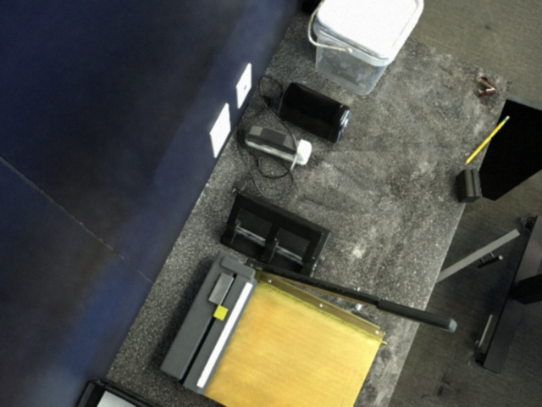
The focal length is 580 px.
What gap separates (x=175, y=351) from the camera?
1.280 meters

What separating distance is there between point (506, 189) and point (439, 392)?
0.789m

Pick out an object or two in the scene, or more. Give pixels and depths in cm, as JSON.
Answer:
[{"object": "white gray electrical appliance", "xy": [268, 142], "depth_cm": 141.9}, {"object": "yellow paper cutter", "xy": [237, 365], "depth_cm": 128.9}, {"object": "black paper tray", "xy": [96, 388], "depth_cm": 124.2}, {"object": "black hole punch", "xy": [256, 218], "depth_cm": 141.5}, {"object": "black electric pencil sharpener", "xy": [295, 103], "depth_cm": 141.3}]

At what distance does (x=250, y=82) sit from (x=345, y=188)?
35.6 cm

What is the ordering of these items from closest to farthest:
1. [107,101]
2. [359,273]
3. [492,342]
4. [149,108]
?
1. [107,101]
2. [149,108]
3. [359,273]
4. [492,342]

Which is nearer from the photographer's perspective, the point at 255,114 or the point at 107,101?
the point at 107,101

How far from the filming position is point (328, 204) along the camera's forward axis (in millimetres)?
1449

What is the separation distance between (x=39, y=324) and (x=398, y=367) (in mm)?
846

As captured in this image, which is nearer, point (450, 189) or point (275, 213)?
point (275, 213)

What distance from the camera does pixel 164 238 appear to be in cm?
130.3

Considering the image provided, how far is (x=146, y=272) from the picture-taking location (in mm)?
1275

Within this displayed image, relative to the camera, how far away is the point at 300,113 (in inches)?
56.07

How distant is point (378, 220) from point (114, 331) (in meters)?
0.678

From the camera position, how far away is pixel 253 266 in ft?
4.434

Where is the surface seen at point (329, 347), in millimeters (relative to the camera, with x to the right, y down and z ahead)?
(131, 324, 1305)

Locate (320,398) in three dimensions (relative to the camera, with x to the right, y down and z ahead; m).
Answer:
(0.109, 0.430, 1.274)

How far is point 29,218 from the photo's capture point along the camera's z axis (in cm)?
65.3

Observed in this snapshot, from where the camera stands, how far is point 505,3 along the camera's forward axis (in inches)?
102.85
